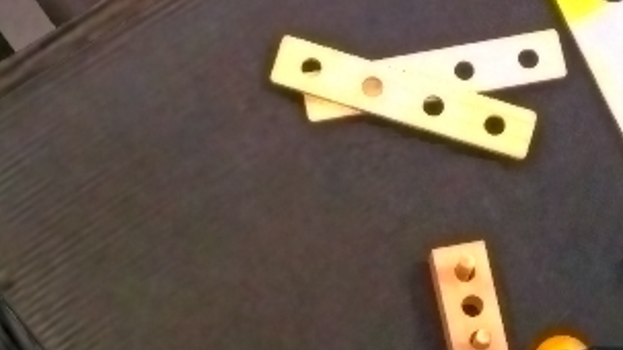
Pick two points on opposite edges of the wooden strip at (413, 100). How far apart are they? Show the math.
True size ≈ 15.0 cm
Opposite edges: (275, 58), (530, 137)
Apparent size = √((530 - 275)² + (137 - 58)²) = 267 px
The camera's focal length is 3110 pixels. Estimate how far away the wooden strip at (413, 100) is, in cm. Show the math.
Depth = focal length × true size / apparent size = 3110 × 15.0 / 267 = 174.7 cm
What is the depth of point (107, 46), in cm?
176.6
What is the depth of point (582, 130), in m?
1.76
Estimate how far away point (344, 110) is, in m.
1.75
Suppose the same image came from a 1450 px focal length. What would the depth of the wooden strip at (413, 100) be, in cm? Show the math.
Depth = focal length × true size / apparent size = 1450 × 15.0 / 267 = 81.5 cm
